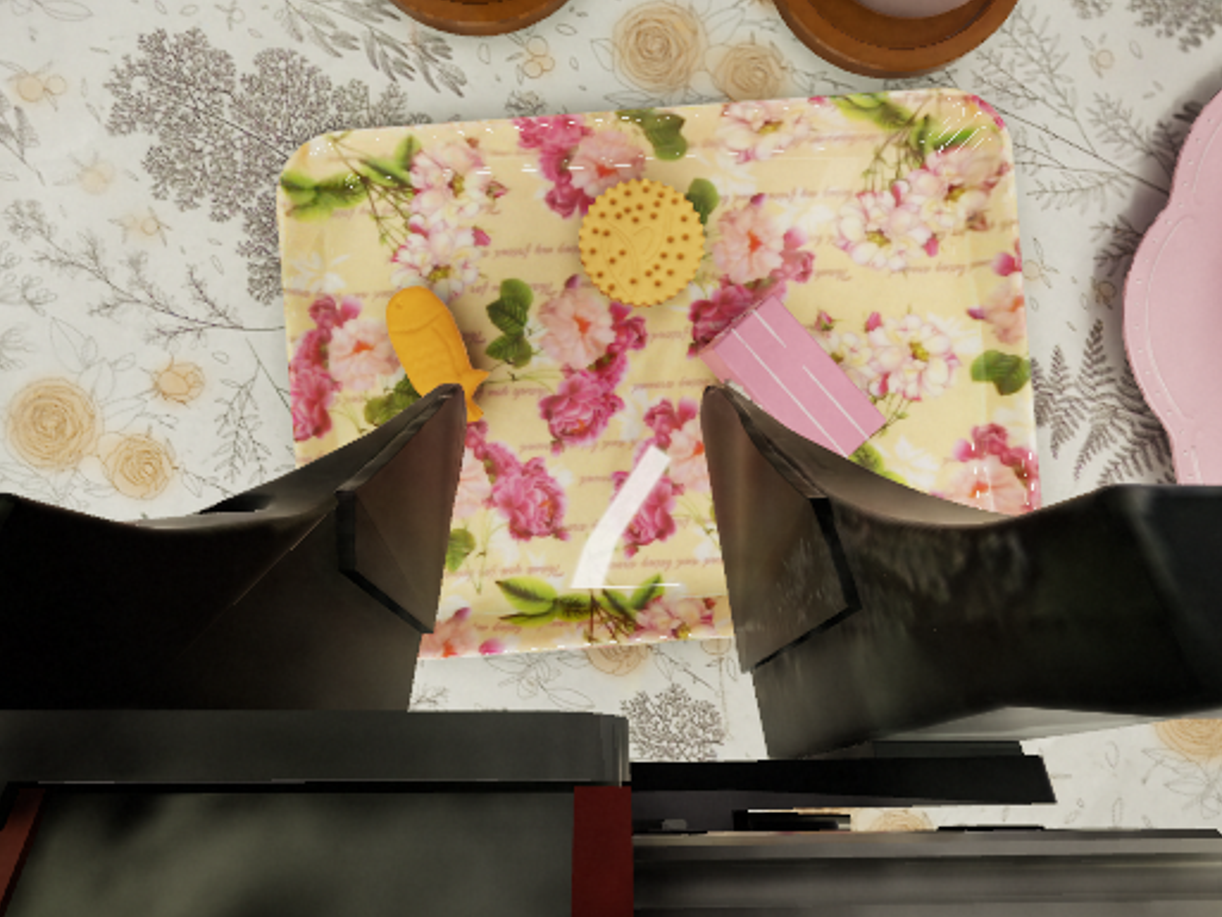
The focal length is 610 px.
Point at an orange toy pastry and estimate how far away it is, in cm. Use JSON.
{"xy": [425, 339], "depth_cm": 24.1}
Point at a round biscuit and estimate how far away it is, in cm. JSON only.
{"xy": [618, 244], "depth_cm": 24.8}
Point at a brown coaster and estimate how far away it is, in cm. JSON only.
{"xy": [494, 8], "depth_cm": 25.2}
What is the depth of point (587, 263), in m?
0.248
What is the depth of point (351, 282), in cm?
25.8
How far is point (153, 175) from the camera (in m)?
0.259
